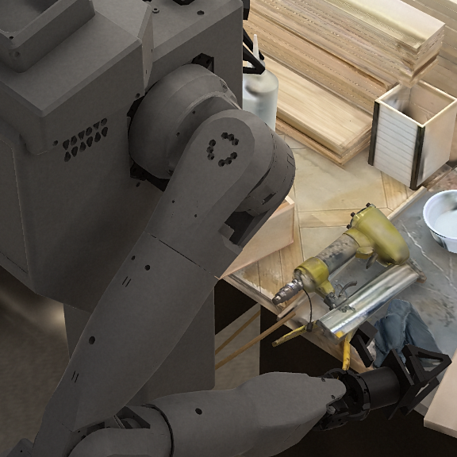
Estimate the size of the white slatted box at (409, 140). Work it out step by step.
True size ≈ 18.7 cm
Opposite edges: (403, 183), (419, 80)
Apparent size = sqrt((419 - 403)^2 + (183 - 80)^2) = 104 px
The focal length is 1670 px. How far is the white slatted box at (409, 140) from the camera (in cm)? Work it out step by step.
Distance from the camera = focal length * true size / apparent size = 1670 * 18.7 / 104 = 300.3 cm
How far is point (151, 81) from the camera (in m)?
2.117
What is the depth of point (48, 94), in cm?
194.4
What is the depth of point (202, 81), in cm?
214.1
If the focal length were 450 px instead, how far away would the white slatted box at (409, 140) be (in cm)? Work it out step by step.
Distance from the camera = focal length * true size / apparent size = 450 * 18.7 / 104 = 80.9 cm
